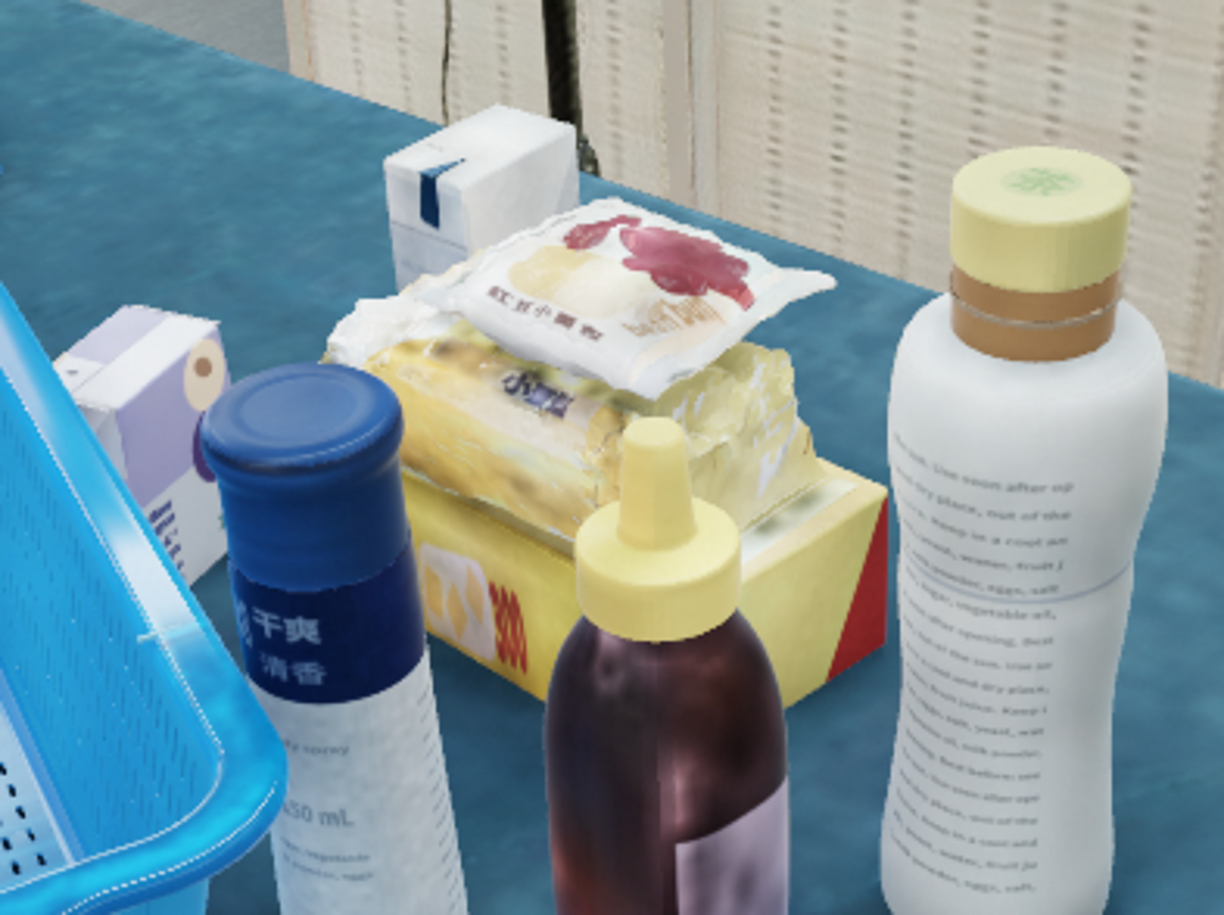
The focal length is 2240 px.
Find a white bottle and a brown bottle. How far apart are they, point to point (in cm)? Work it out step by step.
White bottle: pixel (1026, 844), depth ~ 58.7 cm
Brown bottle: pixel (627, 891), depth ~ 55.9 cm
Difference in the image plane ~ 10.6 cm
Depth difference = 58.7 - 55.9 = 2.8 cm
Straight-line distance = sqrt(difference in the image plane**2 + depth difference**2) = sqrt(10.6**2 + 2.8**2) = 11.0 cm
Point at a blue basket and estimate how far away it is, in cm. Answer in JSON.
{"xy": [91, 589], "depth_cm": 64.1}
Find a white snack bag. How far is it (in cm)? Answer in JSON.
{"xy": [605, 322], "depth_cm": 65.2}
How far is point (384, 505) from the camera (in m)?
0.537
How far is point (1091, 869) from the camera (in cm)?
60.1
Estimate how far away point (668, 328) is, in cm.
65.6
